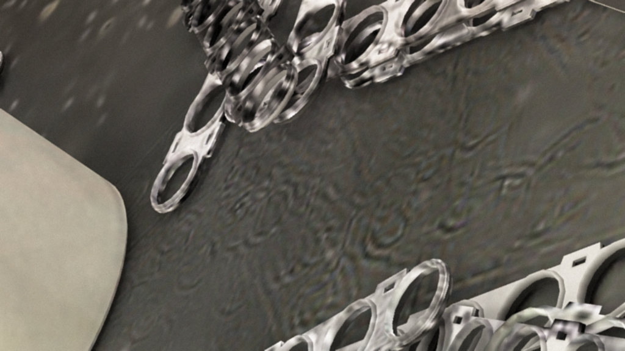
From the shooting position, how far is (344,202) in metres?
0.484

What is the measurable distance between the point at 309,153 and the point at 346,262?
4.5 cm

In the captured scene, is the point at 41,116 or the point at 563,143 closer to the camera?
the point at 563,143

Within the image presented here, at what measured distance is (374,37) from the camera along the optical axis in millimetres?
515

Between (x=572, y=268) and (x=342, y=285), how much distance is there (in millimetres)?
74

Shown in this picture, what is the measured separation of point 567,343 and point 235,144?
18.5 cm

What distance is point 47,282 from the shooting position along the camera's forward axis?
1.740ft

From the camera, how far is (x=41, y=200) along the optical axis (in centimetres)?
53.7

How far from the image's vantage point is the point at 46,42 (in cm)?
67.2

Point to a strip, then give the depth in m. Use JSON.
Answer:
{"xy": [273, 68], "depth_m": 0.513}

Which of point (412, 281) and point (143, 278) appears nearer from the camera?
point (412, 281)

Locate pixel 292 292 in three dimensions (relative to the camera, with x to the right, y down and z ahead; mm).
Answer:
(-4, 24, 480)

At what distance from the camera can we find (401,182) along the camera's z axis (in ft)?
1.542

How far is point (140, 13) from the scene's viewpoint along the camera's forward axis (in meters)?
0.629

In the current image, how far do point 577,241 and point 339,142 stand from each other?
99 millimetres

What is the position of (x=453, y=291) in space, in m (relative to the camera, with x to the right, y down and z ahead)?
(0.026, 0.021, 0.433)

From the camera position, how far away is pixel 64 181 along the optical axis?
54.8 cm

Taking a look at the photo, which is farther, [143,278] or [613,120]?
[143,278]
